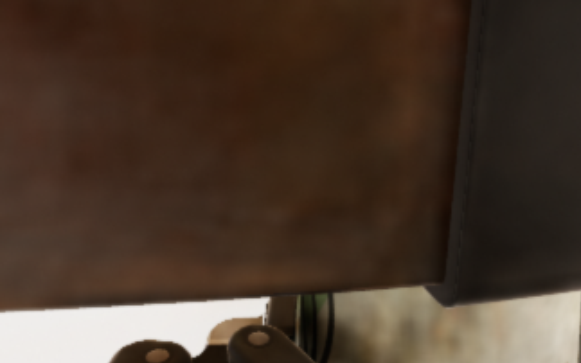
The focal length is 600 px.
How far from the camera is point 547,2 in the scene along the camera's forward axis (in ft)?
0.118

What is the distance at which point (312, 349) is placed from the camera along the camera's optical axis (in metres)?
0.134

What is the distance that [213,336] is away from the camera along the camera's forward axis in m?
0.126

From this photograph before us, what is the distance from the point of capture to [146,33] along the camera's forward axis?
0.035 meters

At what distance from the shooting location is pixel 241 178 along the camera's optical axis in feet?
0.125

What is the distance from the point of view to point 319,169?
38 millimetres

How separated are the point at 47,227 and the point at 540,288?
3.4cm

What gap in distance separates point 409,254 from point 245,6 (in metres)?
0.019

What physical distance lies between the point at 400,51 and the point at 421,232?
0.48 inches

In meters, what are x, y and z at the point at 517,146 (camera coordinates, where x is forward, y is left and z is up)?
(0.038, -0.015, 0.002)

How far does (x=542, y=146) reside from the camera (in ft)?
0.126

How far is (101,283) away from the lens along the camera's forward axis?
0.039m

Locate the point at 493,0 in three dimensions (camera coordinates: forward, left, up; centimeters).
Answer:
(3.5, -1.2, 1.1)

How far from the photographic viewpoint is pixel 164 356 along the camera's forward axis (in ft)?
0.357

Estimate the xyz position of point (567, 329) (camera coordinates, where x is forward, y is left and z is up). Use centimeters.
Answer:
(12.1, -5.9, -3.2)
